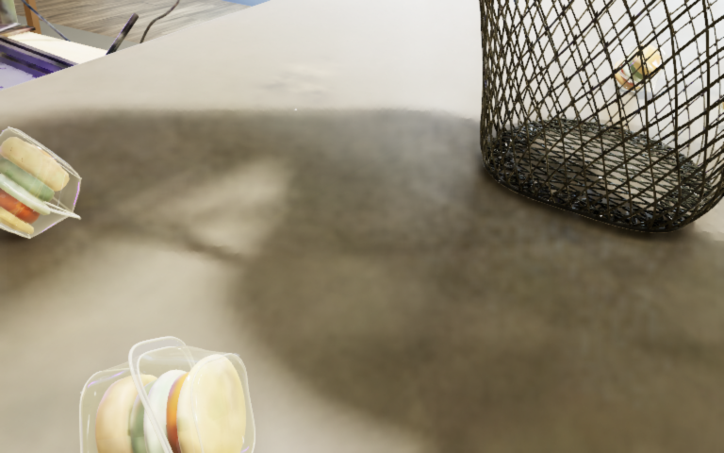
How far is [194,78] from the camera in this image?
1.232ft

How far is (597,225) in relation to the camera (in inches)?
10.57

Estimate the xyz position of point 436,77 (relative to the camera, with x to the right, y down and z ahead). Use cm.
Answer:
(5.6, -11.2, 43.3)

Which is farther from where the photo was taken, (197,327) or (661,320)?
(661,320)

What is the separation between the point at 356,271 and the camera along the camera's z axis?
218mm

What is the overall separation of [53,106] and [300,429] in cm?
25.2

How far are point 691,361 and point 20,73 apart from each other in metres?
0.625

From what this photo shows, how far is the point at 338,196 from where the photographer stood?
265 millimetres

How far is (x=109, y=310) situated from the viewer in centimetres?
18.6

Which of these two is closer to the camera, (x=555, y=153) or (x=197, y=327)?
(x=197, y=327)

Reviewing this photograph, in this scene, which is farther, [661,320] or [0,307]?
[661,320]

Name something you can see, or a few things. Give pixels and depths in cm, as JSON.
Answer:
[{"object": "black basket", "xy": [696, 209], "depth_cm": 25.4}]

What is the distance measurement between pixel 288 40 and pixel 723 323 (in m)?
0.378

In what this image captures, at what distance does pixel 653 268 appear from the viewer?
0.242 metres

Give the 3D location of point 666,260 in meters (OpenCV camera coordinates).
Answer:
(0.131, 0.014, 0.249)

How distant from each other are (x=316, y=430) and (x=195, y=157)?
17.0 cm

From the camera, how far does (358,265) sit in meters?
0.222

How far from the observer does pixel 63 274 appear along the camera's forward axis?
199 millimetres
